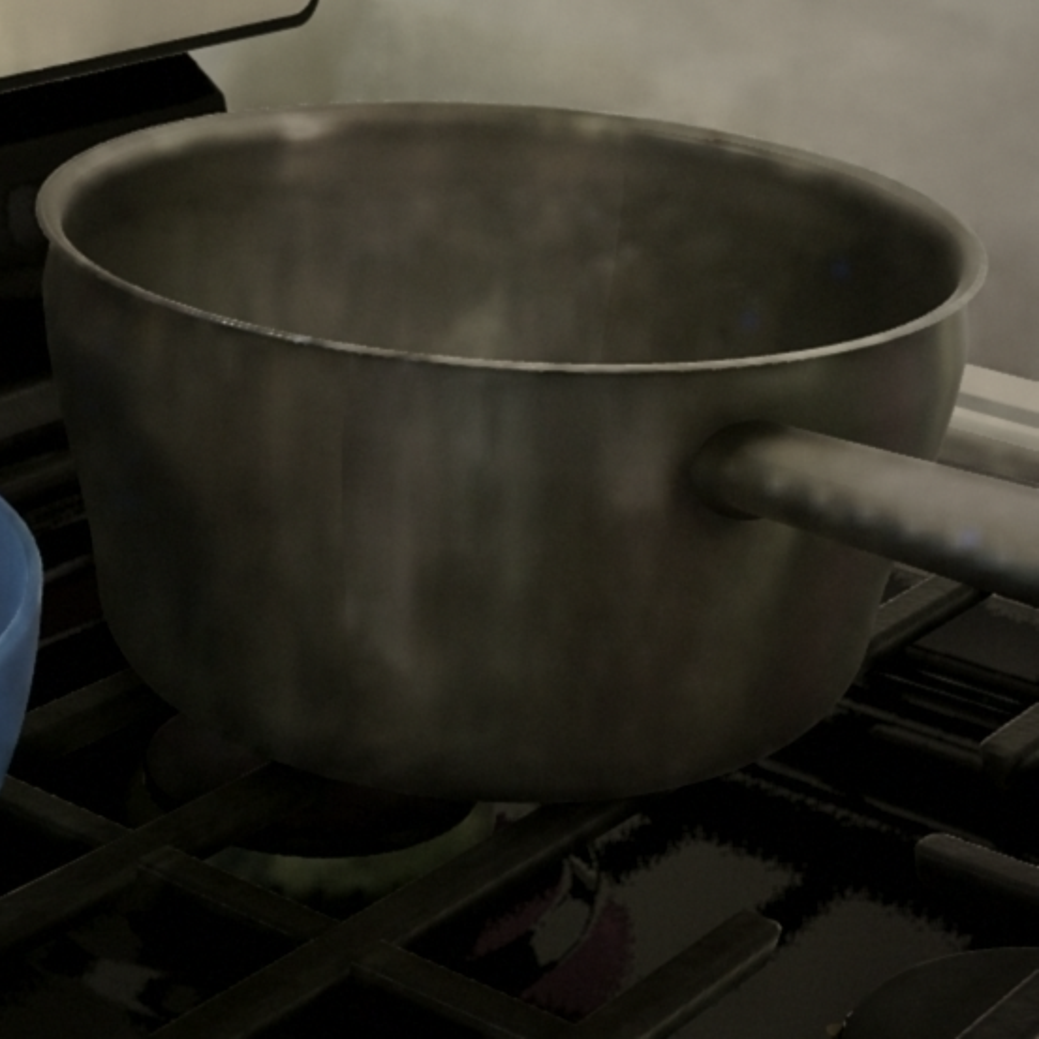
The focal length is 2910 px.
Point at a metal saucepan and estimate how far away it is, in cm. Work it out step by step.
Pixel: (681, 404)
Edges: (79, 480), (952, 413)
Apparent size = √((952 − 79)² + (480 − 413)²) = 876 px
Actual size ≈ 16.8 cm
Depth = focal length × actual size / apparent size = 2910 × 16.8 / 876 = 55.8 cm
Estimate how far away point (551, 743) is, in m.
0.55
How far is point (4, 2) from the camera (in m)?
0.77
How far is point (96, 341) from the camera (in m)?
0.55
